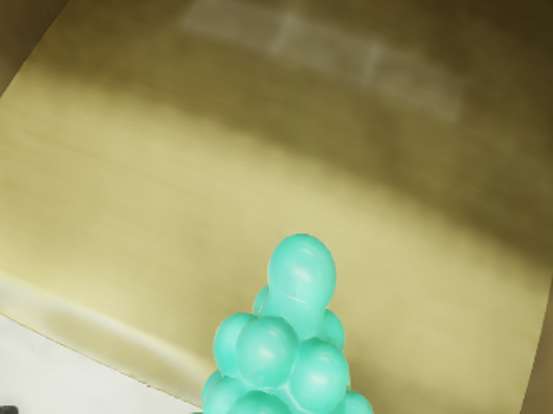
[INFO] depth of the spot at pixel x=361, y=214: 196 mm
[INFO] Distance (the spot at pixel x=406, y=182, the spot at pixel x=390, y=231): 23 mm
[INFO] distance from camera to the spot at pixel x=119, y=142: 196 mm
